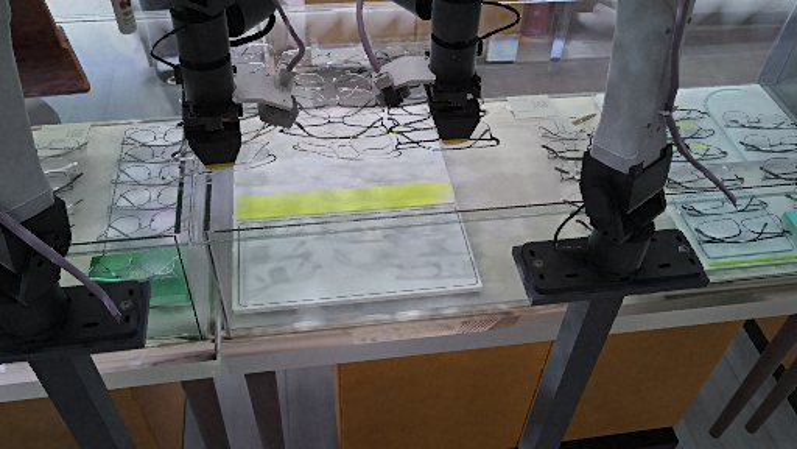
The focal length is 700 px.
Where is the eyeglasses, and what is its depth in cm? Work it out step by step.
Location: (375, 142)
Opposite edges: (351, 143), (393, 143)
Size in the image = 393 − 351 = 42 px
Physical size ≈ 5.7 cm
Distance from the camera = focal length × physical size ÷ size in the image = 700 × 5.7 ÷ 42 = 95.0 cm
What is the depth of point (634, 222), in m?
0.736
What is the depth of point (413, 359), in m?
1.241
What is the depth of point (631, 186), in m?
0.685
